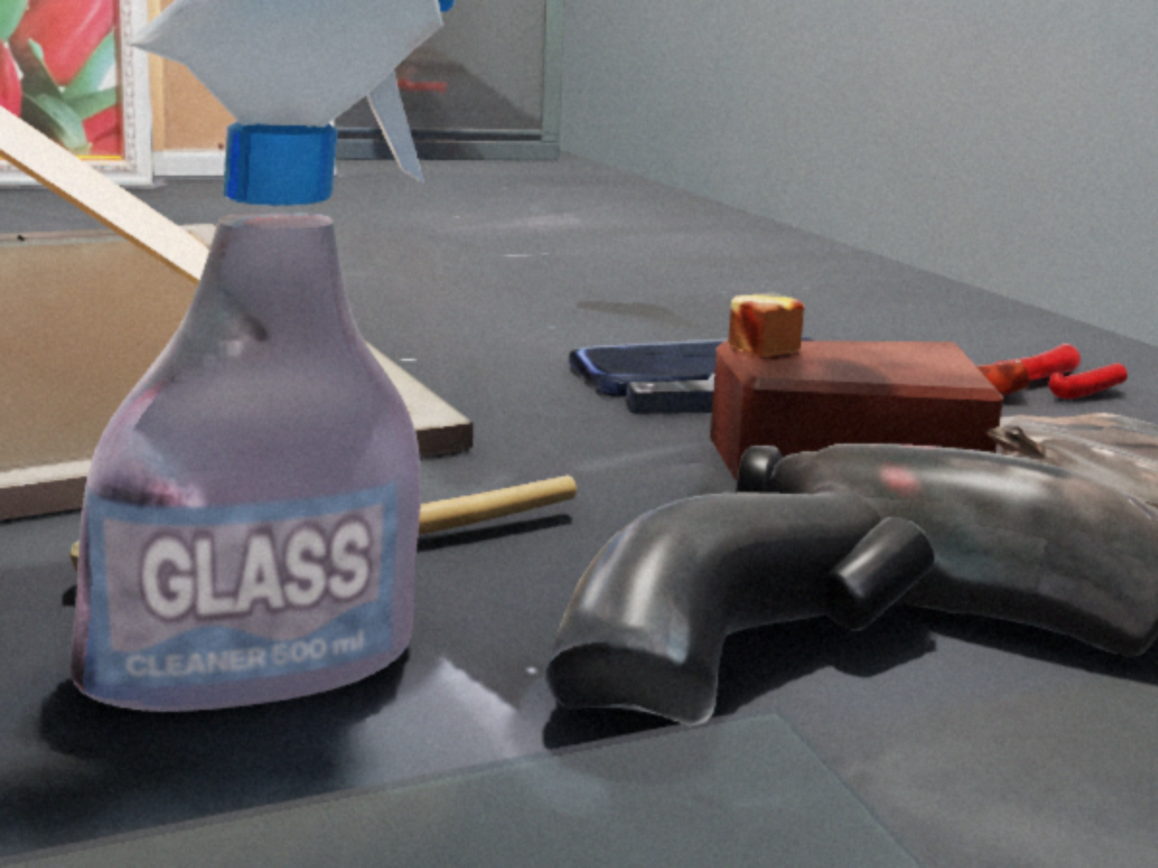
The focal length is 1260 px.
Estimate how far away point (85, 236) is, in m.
0.89
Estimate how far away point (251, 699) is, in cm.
35.9
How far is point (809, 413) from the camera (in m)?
0.53
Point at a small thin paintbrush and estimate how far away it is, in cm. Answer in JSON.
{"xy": [483, 512], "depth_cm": 47.3}
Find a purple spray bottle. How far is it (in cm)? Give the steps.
Pixel: (238, 461)
Edges: (236, 705), (270, 212)
Size in the image = √((270 − 236)² + (705 − 212)²) = 494 px
Physical size ≈ 14.1 cm
Depth = focal length × physical size / size in the image = 1260 × 14.1 / 494 = 36.0 cm
